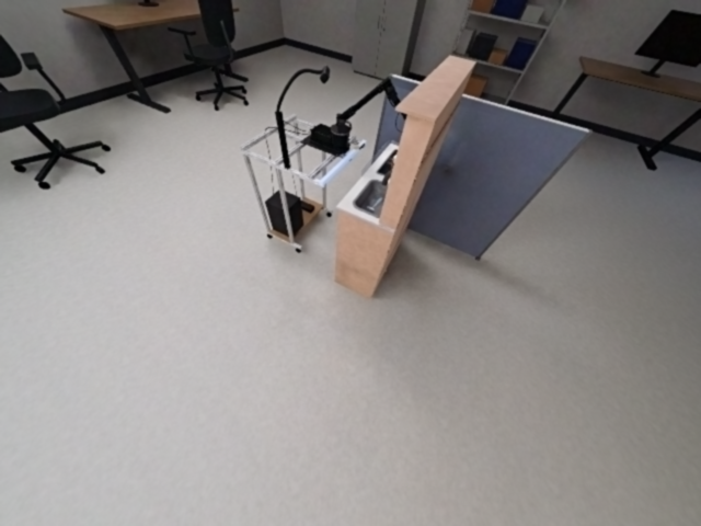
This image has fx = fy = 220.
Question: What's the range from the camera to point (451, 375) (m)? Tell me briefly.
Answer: Around 1.28 m.

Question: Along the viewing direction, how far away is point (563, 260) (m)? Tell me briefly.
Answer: Around 1.86 m.

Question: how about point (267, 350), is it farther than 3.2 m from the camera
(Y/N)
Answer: N

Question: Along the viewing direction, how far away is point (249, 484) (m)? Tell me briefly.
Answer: 0.96 m from the camera.

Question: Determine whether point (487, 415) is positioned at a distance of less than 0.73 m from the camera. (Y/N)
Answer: N

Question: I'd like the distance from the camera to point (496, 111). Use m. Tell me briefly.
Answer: Roughly 1.15 m from the viewpoint.

